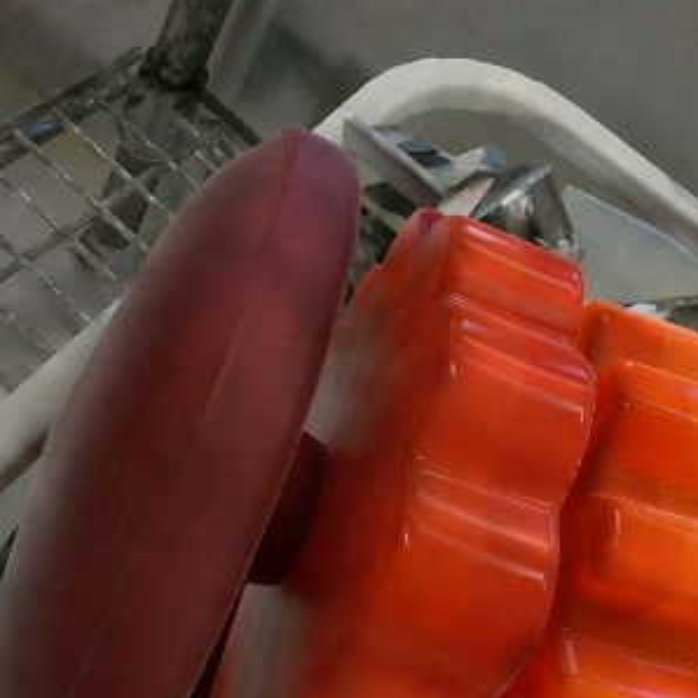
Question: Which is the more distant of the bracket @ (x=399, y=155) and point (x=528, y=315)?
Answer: The bracket @ (x=399, y=155)

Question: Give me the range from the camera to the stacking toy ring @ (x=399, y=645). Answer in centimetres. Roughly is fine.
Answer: Around 21 cm

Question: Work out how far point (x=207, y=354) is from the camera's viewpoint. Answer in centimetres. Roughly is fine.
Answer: Around 21 cm

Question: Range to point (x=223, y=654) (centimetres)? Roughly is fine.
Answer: Around 31 cm

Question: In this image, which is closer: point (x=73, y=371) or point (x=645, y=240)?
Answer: Point (x=73, y=371)

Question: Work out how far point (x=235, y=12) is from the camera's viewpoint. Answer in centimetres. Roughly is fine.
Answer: Around 56 cm

